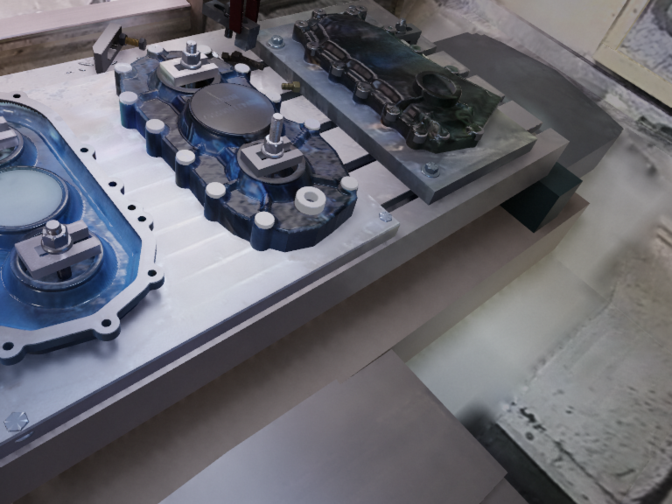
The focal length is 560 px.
Checking: how far is the dark casting at pixel 465,105 from my camera right now in millimeters? Tell me briefly.
Close to 966 millimetres.
Taking the steel clamp at pixel 175,68 as the closer one, how much farther is the dark clamp at pixel 213,10 in millimeters? Tell me briefly.
124 millimetres, approximately.
the metal clamp at pixel 108,47 further than 620 millimetres from cam
yes
what is distance of the point at 485,97 to the camera
[millimeters] Tell me briefly.
That's 1022 millimetres.
Depth reading at the point at 425,45 in millimeters? Tell me briefly.
That's 1239 millimetres.
how much behind the point at 8,381 is the point at 178,197
[millimeters] Tell me briefly.
Depth difference is 205 millimetres.
what is distance of the point at 232,366 to the camera
[millimeters] Tell me briefly.
Looks like 732 millimetres.
which is nearer, the point at 440,153 or the point at 151,143
Tell me briefly.
That's the point at 151,143.
